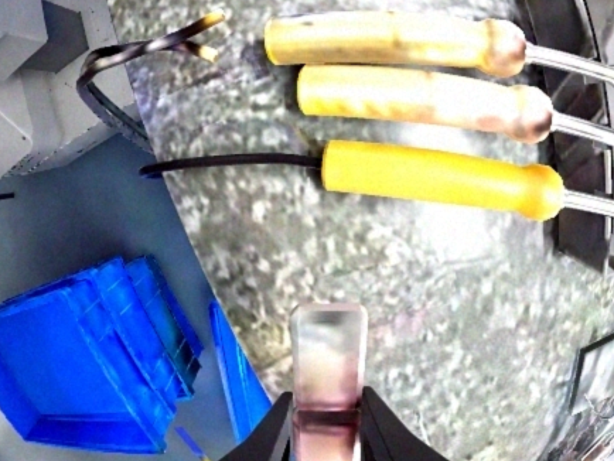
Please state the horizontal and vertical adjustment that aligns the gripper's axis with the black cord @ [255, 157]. left: 0.039 m; up: 0.069 m
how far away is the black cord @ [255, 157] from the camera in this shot 0.180 m
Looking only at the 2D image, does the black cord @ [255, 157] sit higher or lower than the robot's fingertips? higher
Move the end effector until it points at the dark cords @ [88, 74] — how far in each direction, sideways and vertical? left: 0.121 m; up: 0.123 m
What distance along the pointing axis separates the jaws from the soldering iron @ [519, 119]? 0.066 m
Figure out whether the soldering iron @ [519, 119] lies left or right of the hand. right
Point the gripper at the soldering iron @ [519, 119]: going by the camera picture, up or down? up
